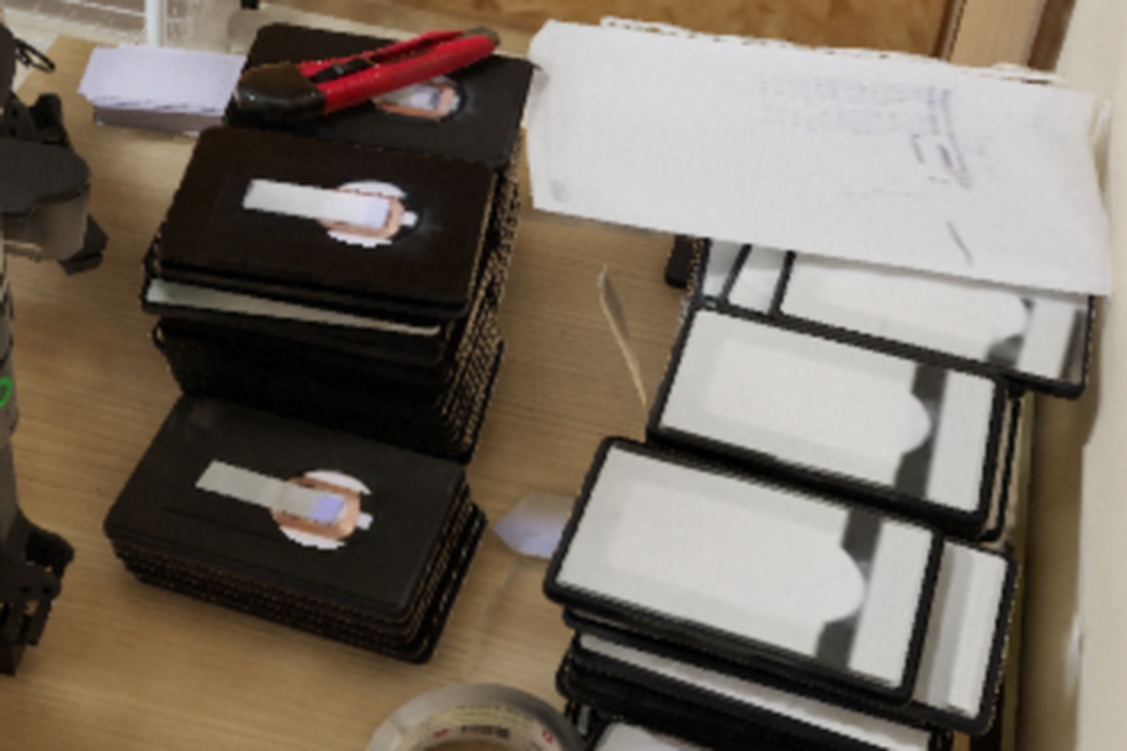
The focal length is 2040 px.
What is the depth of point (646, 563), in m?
0.850
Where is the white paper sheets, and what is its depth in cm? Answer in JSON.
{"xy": [833, 120], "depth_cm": 112.0}
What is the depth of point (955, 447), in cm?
91.6
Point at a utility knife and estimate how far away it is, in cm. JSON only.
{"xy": [390, 75], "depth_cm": 108.2}
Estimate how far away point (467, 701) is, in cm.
88.5
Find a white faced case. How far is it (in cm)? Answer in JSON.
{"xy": [948, 418], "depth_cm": 93.1}
